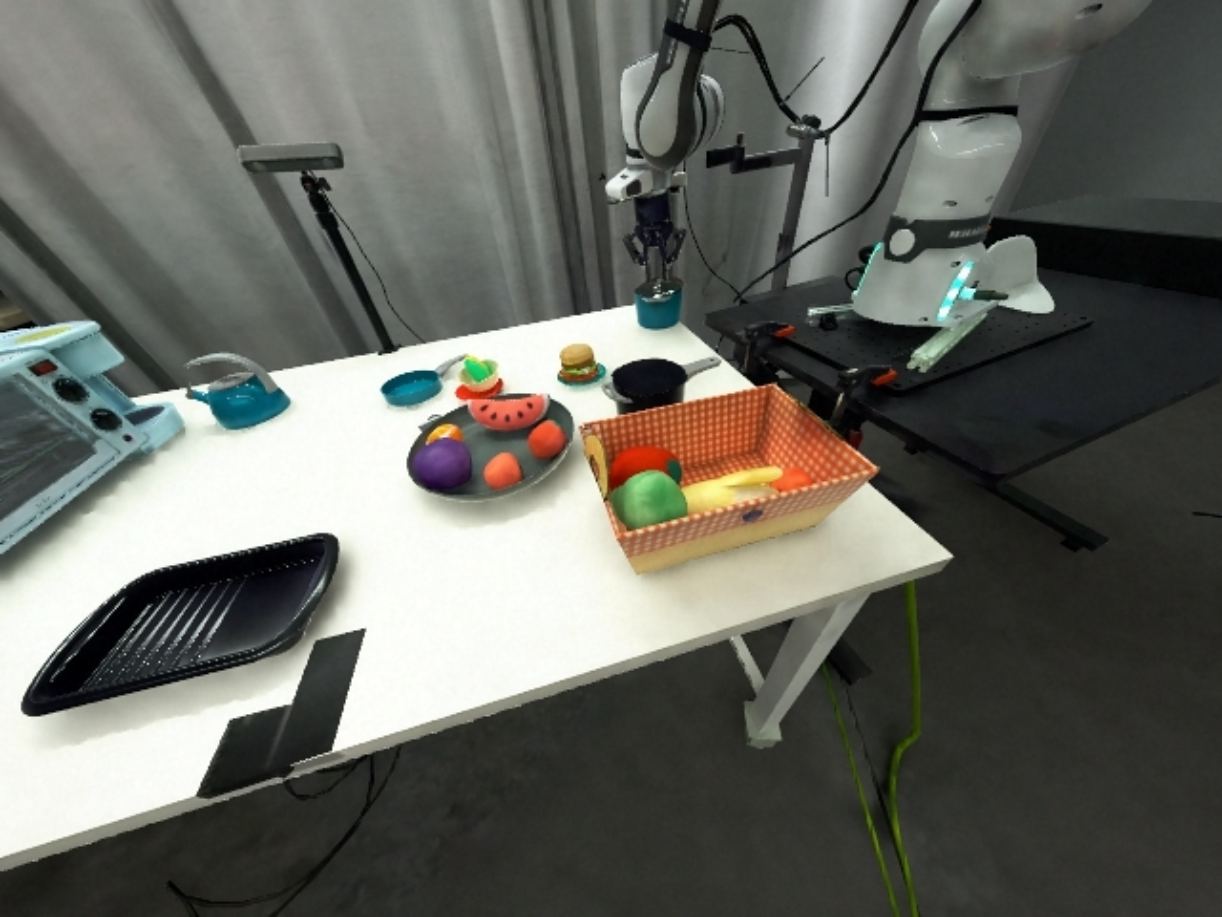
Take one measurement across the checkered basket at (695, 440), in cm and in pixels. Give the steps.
True size ≈ 26.1 cm
Edge pixels: (603, 500), (840, 435)
Apparent size = √((840 − 603)² + (500 − 435)²) = 246 px
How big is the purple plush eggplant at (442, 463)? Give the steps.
True size ≈ 6.8 cm
Edge pixels: (442, 437), (442, 488)
Apparent size = 488 − 437 = 51 px
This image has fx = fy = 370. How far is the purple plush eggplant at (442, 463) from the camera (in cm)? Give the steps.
Distance = focal length × true size ÷ apparent size = 370 × 6.8 ÷ 51 = 49.3 cm
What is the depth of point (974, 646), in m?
0.99
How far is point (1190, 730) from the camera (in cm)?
82.5
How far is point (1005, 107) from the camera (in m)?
0.46
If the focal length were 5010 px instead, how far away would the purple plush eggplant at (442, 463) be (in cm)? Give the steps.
Distance = focal length × true size ÷ apparent size = 5010 × 6.8 ÷ 51 = 668.0 cm
